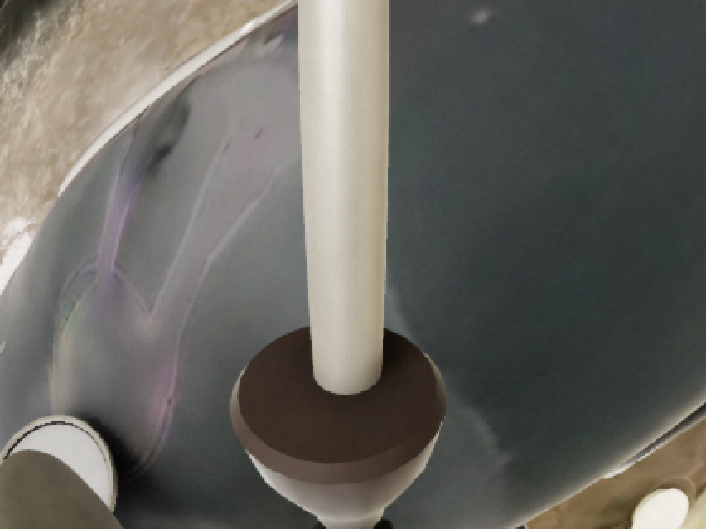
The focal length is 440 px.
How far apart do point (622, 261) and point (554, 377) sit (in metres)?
0.057

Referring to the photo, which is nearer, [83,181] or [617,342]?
[617,342]

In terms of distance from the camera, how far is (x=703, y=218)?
14.0 cm

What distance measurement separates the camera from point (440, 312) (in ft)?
0.519

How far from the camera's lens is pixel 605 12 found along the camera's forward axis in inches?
5.81

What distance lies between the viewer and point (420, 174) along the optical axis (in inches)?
6.31

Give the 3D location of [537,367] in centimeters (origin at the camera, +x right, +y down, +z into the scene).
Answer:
(7.7, 4.3, 16.7)

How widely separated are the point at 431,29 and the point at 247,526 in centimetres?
26.9

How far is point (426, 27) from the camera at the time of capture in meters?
0.168

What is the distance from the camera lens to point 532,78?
154mm

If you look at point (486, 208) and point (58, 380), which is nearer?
point (486, 208)

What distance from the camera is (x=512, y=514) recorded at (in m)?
0.195

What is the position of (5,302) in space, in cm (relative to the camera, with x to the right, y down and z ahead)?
(-28.2, 3.4, 27.6)

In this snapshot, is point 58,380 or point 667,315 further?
point 58,380

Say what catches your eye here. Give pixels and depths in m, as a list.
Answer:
- round white container (662,503): 0.827 m
- dark brown tapered cup (292,448): 0.044 m

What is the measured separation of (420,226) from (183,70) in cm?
24.7

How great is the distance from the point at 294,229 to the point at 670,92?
0.169m

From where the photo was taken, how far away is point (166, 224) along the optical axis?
0.197 meters
